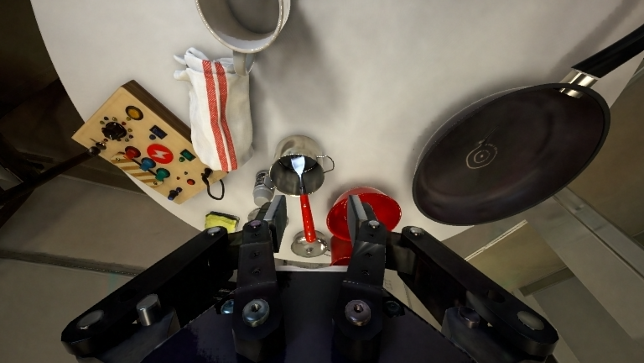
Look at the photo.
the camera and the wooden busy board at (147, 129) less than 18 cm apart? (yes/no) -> No.
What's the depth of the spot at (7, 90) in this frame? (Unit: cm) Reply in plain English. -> The camera sees the spot at (7, 90) at a depth of 103 cm.
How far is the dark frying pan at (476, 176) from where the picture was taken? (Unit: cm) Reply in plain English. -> The dark frying pan at (476, 176) has a depth from the camera of 49 cm.
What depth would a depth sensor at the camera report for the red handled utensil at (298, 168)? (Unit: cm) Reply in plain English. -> Looking through the camera, the red handled utensil at (298, 168) is about 42 cm away.
